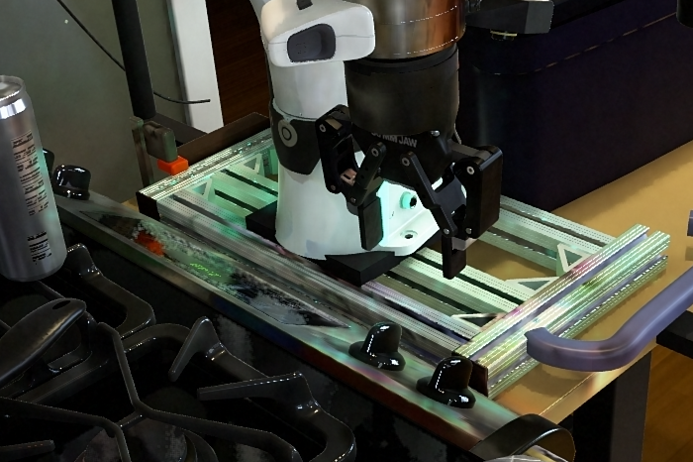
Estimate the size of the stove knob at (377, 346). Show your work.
Physical size ≈ 4.1 cm
Endpoints: (349, 346), (398, 346)
Size in pixels = 398 - 349 = 49 px
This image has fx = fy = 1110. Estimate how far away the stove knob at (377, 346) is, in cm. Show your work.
Depth = focal length × physical size / size in pixels = 1110 × 4.1 / 49 = 92.9 cm
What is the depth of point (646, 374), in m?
1.396
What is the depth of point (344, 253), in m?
1.069
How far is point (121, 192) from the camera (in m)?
1.830
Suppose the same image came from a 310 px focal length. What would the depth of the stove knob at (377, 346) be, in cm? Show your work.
Depth = focal length × physical size / size in pixels = 310 × 4.1 / 49 = 25.9 cm
